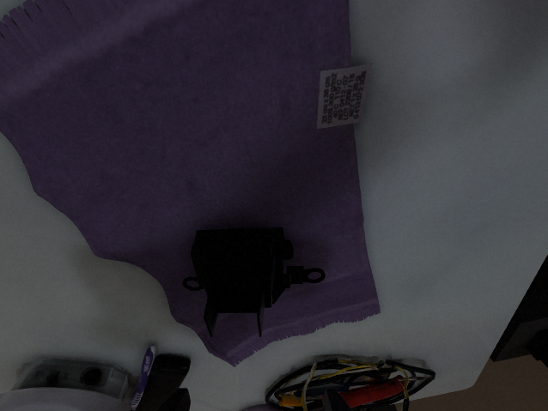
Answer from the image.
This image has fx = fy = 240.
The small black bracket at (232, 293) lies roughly 6.3cm from the fingertips.
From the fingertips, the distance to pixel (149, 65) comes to 15.9cm.
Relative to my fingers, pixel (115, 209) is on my left.
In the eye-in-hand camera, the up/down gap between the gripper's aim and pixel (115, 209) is 5.3cm up.
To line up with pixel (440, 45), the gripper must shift right.
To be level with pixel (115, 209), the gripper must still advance 8.8cm.
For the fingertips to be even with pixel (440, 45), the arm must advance 8.9cm.
